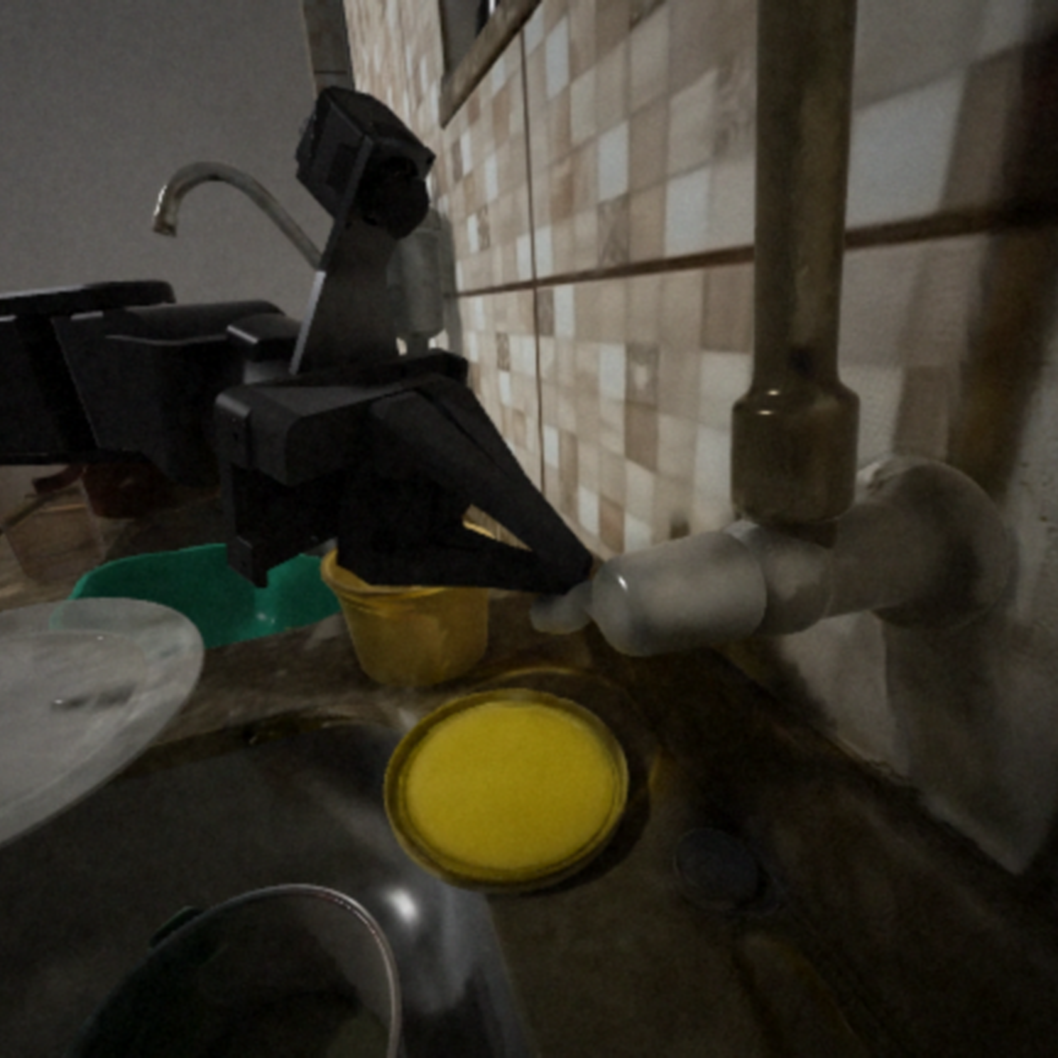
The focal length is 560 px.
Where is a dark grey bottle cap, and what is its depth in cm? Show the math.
Position in the image: (704, 855)
Endpoints: (674, 869), (756, 869)
Size in the image = 756 - 674 = 82 px
Physical size ≈ 3.2 cm
Distance from the camera = focal length × physical size / size in the image = 560 × 3.2 / 82 = 21.9 cm
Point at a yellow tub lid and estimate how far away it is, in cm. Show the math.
Position in the image: (515, 750)
Endpoints: (385, 791), (626, 791)
Size in the image = 626 - 385 = 241 px
Physical size ≈ 11.6 cm
Distance from the camera = focal length × physical size / size in the image = 560 × 11.6 / 241 = 27.0 cm
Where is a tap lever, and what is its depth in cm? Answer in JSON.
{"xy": [569, 620], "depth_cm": 16.1}
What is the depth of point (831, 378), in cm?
12.0
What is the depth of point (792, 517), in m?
0.126
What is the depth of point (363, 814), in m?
0.373
